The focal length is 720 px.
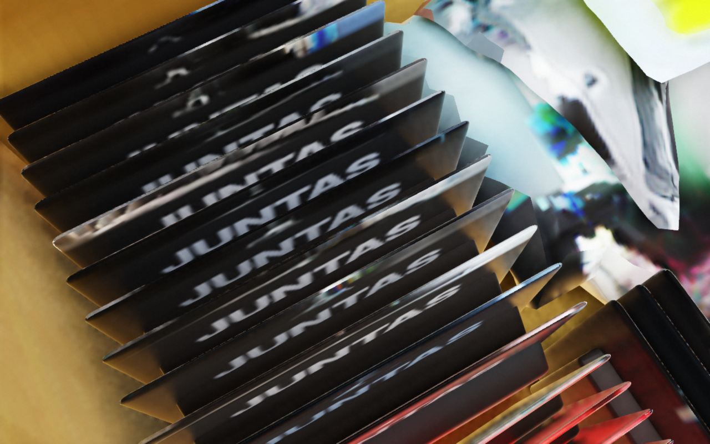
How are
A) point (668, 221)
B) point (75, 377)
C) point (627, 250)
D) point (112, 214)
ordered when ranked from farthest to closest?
point (627, 250), point (668, 221), point (112, 214), point (75, 377)

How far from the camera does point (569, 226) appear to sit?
282 millimetres

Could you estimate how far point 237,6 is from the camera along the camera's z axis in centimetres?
27.0

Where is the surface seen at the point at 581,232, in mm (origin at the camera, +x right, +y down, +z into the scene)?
(89, 4, 283)

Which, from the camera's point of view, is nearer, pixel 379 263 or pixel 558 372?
pixel 379 263

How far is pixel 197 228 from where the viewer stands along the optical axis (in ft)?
0.796

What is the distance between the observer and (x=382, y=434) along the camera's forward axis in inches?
9.55

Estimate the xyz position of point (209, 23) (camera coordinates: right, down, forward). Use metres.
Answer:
(-0.055, -0.075, 0.270)

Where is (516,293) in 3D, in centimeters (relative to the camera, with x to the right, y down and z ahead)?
(5.1, 2.3, 22.8)

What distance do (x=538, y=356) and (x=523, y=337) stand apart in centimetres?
4.0

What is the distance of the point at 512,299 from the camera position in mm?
235

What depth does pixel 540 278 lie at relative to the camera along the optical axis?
0.748 ft

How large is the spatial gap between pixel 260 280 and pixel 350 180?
4.5 centimetres

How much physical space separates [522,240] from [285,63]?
0.108 metres

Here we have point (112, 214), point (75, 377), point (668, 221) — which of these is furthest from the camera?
point (668, 221)

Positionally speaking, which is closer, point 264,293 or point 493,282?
point 264,293

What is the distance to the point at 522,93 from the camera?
298 millimetres

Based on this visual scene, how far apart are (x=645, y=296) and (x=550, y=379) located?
0.085 m

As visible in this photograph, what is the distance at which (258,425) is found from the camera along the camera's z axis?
0.249 metres

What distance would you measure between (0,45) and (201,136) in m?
0.073

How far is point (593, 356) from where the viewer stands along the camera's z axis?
260 millimetres

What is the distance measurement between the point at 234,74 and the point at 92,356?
109 millimetres
